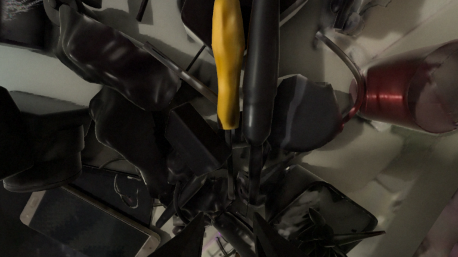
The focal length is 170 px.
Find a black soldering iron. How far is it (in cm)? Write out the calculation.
Location: (265, 62)
Edges: (242, 100), (273, 103)
Apparent size = sqrt((273 - 242)^2 + (103 - 100)^2) = 31 px
Actual size ≈ 2.4 cm
Depth = focal length * actual size / apparent size = 170 * 2.4 / 31 = 13.2 cm
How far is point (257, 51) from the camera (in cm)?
12.0
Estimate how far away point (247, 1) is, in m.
0.132
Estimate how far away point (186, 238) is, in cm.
8.4
